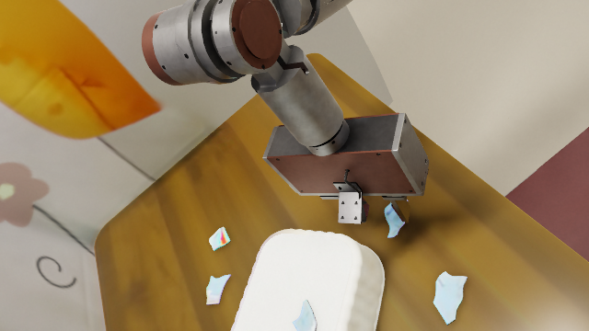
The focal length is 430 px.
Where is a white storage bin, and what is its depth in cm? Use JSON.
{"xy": [338, 290], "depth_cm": 47.6}
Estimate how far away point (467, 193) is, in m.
0.53
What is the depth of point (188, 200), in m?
0.80
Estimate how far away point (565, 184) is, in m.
0.90
